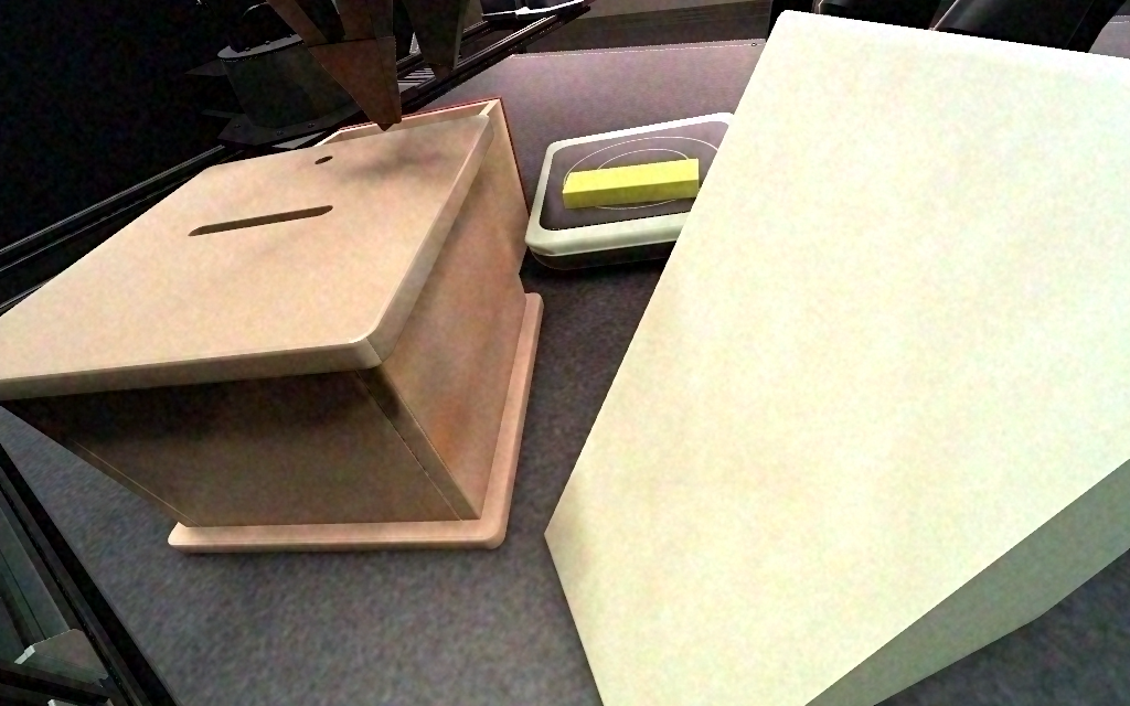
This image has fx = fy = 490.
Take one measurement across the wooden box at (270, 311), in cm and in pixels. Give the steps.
Real span ≈ 17.5 cm
Edge pixels: (269, 154), (274, 552)
Span in the image = sqrt((274 - 269)^2 + (552 - 154)^2) = 398 px
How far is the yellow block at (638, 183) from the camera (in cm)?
27.9
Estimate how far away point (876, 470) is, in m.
0.076
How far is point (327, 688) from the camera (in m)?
0.164
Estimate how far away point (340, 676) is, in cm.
16.6
